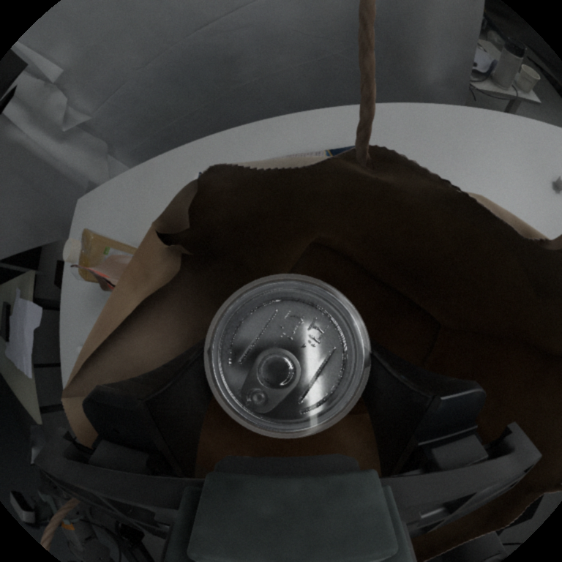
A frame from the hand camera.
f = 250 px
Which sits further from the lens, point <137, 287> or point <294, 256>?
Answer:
Point <294, 256>.
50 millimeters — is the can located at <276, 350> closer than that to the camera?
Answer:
No.
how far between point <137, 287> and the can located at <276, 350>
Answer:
84 millimeters.
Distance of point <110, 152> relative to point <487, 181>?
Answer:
1232 millimeters.
